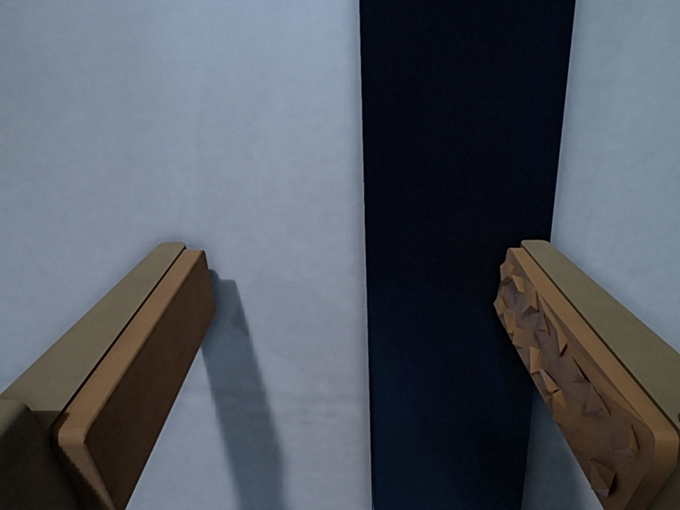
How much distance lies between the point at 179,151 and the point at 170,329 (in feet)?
0.108

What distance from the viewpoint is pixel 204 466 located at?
0.085 m

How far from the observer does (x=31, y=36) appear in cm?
6.6

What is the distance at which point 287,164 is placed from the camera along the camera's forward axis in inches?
2.77

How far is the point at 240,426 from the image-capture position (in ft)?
0.272

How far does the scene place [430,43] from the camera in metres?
0.059

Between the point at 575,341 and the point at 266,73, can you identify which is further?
the point at 266,73

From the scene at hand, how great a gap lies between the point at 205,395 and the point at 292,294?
0.091ft

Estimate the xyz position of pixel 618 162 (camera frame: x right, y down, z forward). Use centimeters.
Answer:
(4.7, -1.6, 7.0)

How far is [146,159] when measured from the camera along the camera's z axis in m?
0.070

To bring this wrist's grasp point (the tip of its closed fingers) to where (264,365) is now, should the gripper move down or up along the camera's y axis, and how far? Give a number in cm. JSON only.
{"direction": "down", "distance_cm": 1.7}

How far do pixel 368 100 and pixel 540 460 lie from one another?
7.8cm

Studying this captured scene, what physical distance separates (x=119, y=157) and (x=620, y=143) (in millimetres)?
84

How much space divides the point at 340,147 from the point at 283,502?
0.073 m

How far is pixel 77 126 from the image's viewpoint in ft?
0.227

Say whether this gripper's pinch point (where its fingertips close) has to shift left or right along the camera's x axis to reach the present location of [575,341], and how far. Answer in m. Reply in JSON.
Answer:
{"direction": "right", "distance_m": 0.024}

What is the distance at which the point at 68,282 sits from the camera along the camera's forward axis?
0.249 ft

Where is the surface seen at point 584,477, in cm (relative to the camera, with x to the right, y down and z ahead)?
(5.0, 4.6, 8.5)

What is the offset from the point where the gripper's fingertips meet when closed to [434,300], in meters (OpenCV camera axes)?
(0.014, 0.004, 0.002)

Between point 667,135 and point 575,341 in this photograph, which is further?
point 667,135

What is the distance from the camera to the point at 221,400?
8.1 cm

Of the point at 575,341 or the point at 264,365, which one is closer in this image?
the point at 575,341

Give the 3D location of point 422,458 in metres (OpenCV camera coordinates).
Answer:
(0.016, 0.039, 0.079)

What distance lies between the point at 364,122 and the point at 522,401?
0.186 ft

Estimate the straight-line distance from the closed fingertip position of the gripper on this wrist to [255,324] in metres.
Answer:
0.022
